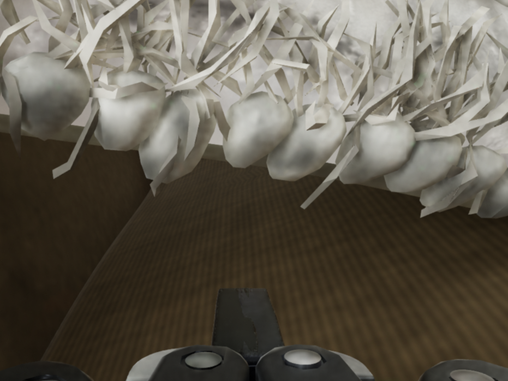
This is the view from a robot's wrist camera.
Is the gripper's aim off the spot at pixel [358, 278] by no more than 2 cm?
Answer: no
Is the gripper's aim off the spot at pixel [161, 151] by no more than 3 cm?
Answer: no
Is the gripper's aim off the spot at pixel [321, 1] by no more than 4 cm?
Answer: no
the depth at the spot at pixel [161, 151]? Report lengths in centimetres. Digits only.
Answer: 11.4
